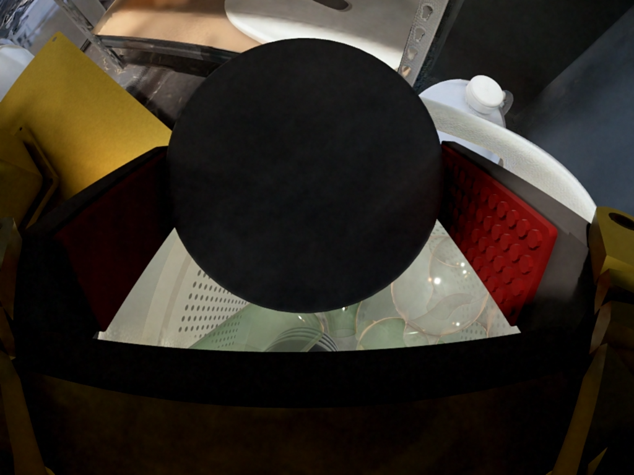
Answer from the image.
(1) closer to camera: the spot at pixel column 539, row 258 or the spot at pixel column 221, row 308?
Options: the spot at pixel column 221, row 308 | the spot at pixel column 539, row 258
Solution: the spot at pixel column 539, row 258
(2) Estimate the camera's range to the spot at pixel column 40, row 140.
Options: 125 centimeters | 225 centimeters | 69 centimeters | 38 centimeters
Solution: 38 centimeters
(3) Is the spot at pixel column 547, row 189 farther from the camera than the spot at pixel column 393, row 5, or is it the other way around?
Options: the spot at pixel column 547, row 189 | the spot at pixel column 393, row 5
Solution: the spot at pixel column 393, row 5
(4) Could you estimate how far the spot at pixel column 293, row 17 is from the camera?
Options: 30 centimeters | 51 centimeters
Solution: 51 centimeters
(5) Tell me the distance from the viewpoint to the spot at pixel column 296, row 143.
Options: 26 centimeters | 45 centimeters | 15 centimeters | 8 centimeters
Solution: 8 centimeters
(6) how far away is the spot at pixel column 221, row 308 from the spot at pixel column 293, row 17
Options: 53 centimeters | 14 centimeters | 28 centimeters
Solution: 53 centimeters
